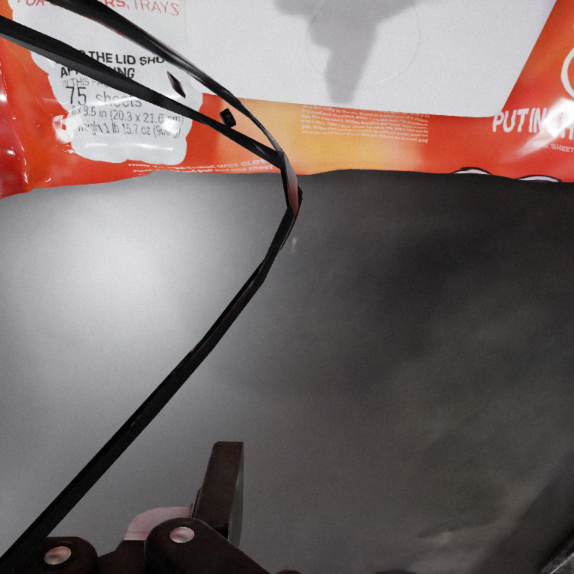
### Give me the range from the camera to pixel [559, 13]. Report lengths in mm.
197 mm

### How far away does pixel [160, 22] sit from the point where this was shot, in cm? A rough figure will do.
20 cm

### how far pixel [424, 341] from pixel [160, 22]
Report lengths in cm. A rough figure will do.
20 cm

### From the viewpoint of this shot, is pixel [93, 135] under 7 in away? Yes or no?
no

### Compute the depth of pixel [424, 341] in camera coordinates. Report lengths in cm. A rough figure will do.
32 cm

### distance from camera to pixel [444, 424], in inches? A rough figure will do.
14 in

